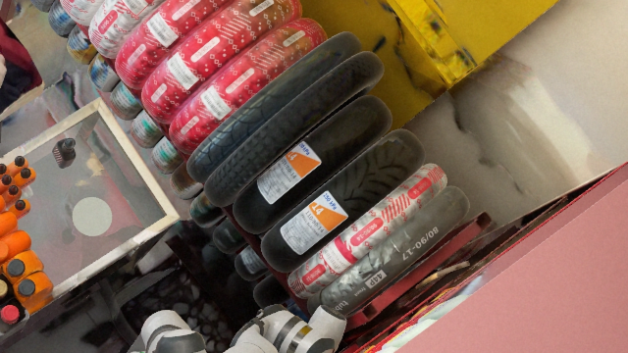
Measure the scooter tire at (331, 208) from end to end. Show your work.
Real size ≈ 51.4 cm
Opposite edges: (267, 261), (417, 139)
Size in the image = √((417 − 267)² + (261 − 139)²) = 193 px
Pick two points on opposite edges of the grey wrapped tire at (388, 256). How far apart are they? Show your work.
Real size ≈ 9.4 cm
Opposite edges: (378, 243), (402, 272)
Size in the image = √((402 − 378)² + (272 − 243)²) = 38 px
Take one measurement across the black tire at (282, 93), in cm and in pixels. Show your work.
Real size ≈ 56.6 cm
Opposite edges: (188, 173), (354, 34)
Size in the image = √((354 − 188)² + (173 − 34)²) = 217 px
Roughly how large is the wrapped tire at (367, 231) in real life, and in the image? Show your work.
Real size ≈ 50.9 cm
Opposite edges: (293, 292), (443, 170)
Size in the image = √((443 − 293)² + (292 − 170)²) = 193 px
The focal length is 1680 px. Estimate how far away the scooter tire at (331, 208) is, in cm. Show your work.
Depth = focal length × real size ÷ size in the image = 1680 × 51.4 ÷ 193 = 447.4 cm
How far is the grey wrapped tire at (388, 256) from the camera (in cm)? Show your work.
Depth = focal length × real size ÷ size in the image = 1680 × 9.4 ÷ 38 = 415.6 cm
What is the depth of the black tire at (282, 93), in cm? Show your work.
Depth = focal length × real size ÷ size in the image = 1680 × 56.6 ÷ 217 = 438.2 cm
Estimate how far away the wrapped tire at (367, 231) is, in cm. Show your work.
Depth = focal length × real size ÷ size in the image = 1680 × 50.9 ÷ 193 = 443.1 cm
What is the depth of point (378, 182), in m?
4.29
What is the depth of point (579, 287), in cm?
359.5
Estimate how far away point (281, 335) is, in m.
3.82
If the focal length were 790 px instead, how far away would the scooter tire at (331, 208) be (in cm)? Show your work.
Depth = focal length × real size ÷ size in the image = 790 × 51.4 ÷ 193 = 210.4 cm
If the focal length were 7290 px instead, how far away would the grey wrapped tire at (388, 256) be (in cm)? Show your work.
Depth = focal length × real size ÷ size in the image = 7290 × 9.4 ÷ 38 = 1803.3 cm
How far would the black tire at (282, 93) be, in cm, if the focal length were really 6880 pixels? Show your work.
Depth = focal length × real size ÷ size in the image = 6880 × 56.6 ÷ 217 = 1794.5 cm
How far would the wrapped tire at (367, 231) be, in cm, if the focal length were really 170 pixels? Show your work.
Depth = focal length × real size ÷ size in the image = 170 × 50.9 ÷ 193 = 44.8 cm
